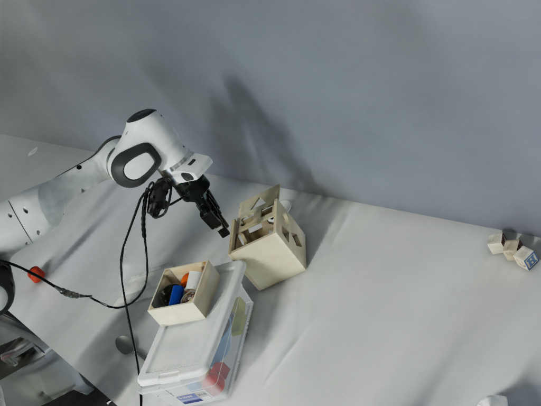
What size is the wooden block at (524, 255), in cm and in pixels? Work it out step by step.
True size ≈ 4.1 cm
Edge pixels: (518, 250), (534, 265)
Size in the image = sqrt((534 - 518)^2 + (265 - 250)^2) = 22 px
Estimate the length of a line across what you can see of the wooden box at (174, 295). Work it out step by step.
True size ≈ 15.8 cm
Edge pixels: (151, 300), (217, 287)
Size in the image = sqrt((217 - 151)^2 + (300 - 287)^2) = 67 px
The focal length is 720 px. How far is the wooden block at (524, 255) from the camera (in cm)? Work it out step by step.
Depth = focal length * true size / size in the image = 720 * 4.1 / 22 = 134.2 cm
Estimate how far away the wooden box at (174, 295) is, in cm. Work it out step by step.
Depth = focal length * true size / size in the image = 720 * 15.8 / 67 = 169.8 cm
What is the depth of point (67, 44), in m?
2.404
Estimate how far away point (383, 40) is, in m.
1.281
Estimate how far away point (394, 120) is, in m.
1.457
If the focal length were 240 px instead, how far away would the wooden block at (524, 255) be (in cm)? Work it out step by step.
Depth = focal length * true size / size in the image = 240 * 4.1 / 22 = 44.7 cm
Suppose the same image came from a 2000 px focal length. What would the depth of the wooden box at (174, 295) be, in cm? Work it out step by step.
Depth = focal length * true size / size in the image = 2000 * 15.8 / 67 = 471.6 cm
